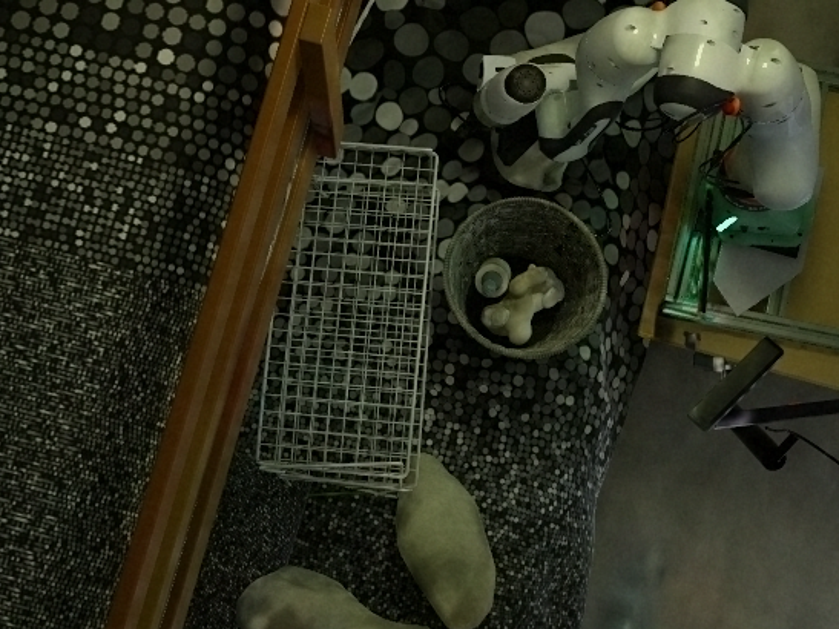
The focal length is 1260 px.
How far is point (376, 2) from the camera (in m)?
2.555
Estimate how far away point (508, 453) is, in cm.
240.0
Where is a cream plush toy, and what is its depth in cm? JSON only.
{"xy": [525, 293], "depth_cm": 232.6}
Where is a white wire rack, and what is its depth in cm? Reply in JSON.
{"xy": [368, 484], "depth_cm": 221.8}
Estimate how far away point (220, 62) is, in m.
1.577
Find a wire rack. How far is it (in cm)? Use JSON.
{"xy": [322, 467], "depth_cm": 202.3}
